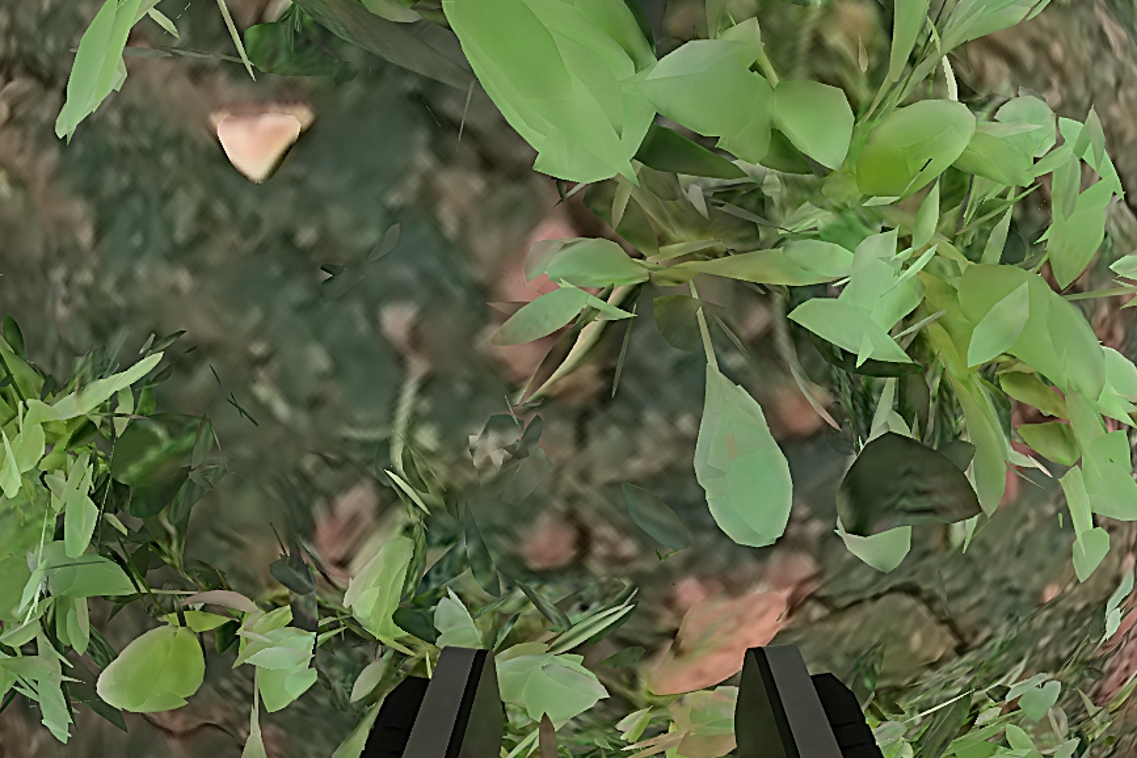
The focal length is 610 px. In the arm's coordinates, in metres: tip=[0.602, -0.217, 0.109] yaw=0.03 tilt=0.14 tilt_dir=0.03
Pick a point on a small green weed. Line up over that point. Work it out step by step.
Small green weed: at (757, 488)
Where the gripper would land: (580, 524)
Error right in the picture ≈ 0.026 m
Error up in the picture ≈ 0.026 m
Picture right, in the arm's axes = (cos(yaw), sin(yaw)) = (cos(0.03), sin(0.03)) = (1.000, 0.030)
Picture up, in the arm's axes = (-sin(yaw), cos(yaw)) = (-0.030, 1.000)
Move = error right × picture right + error up × picture up = 0.026 × (1.000, 0.030) + 0.026 × (-0.030, 1.000) = (0.025, 0.027) m
New position = tip + move = (0.602, -0.217) + (0.025, 0.027) = (0.627, -0.190) m
Length of the move = √(0.025² + 0.027²) = 0.037 m
Lined up before the move (within 0.02 m)? 0.037 ≥ 0.02, so no
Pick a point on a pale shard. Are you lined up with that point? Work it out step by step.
Pale shard: at (255, 156)
Where the gripper would land: (580, 524)
Error right in the picture ≈ -0.063 m
Error up in the picture ≈ 0.082 m
Picture right, in the arm's axes = (cos(yaw), sin(yaw)) = (cos(0.03), sin(0.03)) = (1.000, 0.030)
Picture up, in the arm's axes = (-sin(yaw), cos(yaw)) = (-0.030, 1.000)
Move = error right × picture right + error up × picture up = -0.063 × (1.000, 0.030) + 0.082 × (-0.030, 1.000) = (-0.065, 0.080) m
New position = tip + move = (0.602, -0.217) + (-0.065, 0.080) = (0.537, -0.137) m
Length of the move = √((-0.065)² + 0.080²) = 0.103 m
Lined up (within 0.02 m)? 0.103 ≥ 0.02, so no
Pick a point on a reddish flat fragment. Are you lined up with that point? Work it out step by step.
Reddish flat fragment: at (694, 664)
Where the gripper would land: (580, 524)
Error right in the picture ≈ 0.025 m
Error up in the picture ≈ -0.037 m
Picture right, in the arm's axes = (cos(yaw), sin(yaw)) = (cos(0.03), sin(0.03)) = (1.000, 0.030)
Picture up, in the arm's axes = (-sin(yaw), cos(yaw)) = (-0.030, 1.000)
Move = error right × picture right + error up × picture up = 0.025 × (1.000, 0.030) + (-0.037) × (-0.030, 1.000) = (0.026, -0.036) m
New position = tip + move = (0.602, -0.217) + (0.026, -0.036) = (0.628, -0.253) m
Length of the move = √(0.026² + (-0.036)²) = 0.044 m
Lined up (within 0.02 m)? 0.044 ≥ 0.02, so no
